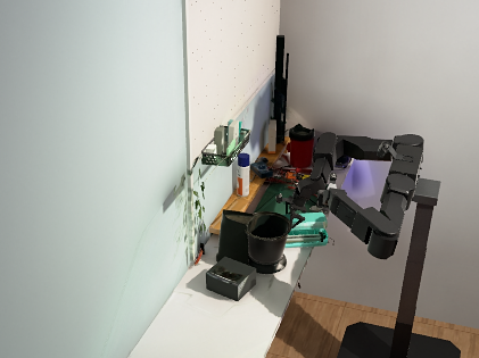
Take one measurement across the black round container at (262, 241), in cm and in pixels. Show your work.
Actual span ≈ 22.4 cm
Edge pixels: (256, 261), (273, 212)
Span in pixels = √((273 - 256)² + (261 - 212)²) = 52 px
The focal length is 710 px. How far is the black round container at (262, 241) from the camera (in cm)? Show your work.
Depth = focal length × actual span / span in pixels = 710 × 22.4 / 52 = 305.8 cm
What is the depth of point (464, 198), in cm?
380.5
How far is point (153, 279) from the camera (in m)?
2.571
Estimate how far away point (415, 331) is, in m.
4.173
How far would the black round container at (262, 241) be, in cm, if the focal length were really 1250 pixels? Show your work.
Depth = focal length × actual span / span in pixels = 1250 × 22.4 / 52 = 538.5 cm
